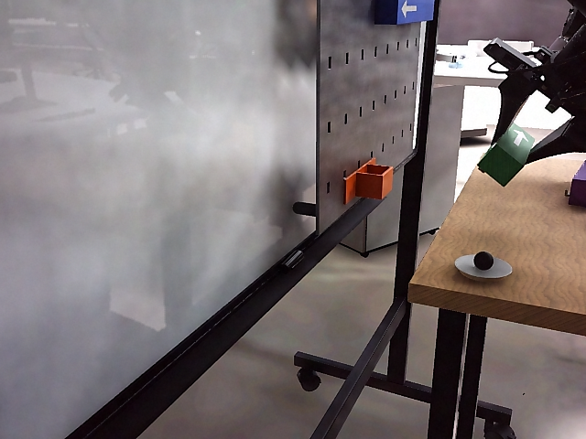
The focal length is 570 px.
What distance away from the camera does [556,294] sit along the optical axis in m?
0.495

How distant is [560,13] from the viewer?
194.9 cm

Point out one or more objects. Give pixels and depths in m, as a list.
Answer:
- dish [504, 270]: 0.528 m
- green chute [504, 167]: 0.550 m
- pegboard [381, 105]: 0.746 m
- orange square container [368, 177]: 0.672 m

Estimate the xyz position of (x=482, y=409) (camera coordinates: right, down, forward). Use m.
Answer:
(0.422, 0.422, 1.267)

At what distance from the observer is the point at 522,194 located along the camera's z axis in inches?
29.86

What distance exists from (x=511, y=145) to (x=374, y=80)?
201mm

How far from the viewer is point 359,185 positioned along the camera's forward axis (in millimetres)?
680

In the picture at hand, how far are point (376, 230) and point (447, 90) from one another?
2.014ft

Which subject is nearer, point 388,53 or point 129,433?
point 129,433

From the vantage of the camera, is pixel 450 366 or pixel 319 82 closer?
pixel 319 82

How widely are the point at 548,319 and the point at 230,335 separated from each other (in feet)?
0.883

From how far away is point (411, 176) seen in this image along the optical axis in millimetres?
1174

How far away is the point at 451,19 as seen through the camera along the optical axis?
84.51 inches

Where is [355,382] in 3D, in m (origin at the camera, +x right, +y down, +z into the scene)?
(0.108, 0.283, 0.986)

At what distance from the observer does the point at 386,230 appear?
2.246 meters

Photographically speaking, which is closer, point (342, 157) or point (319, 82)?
point (319, 82)

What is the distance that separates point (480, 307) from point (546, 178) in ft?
1.339

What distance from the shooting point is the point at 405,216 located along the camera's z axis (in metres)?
1.208
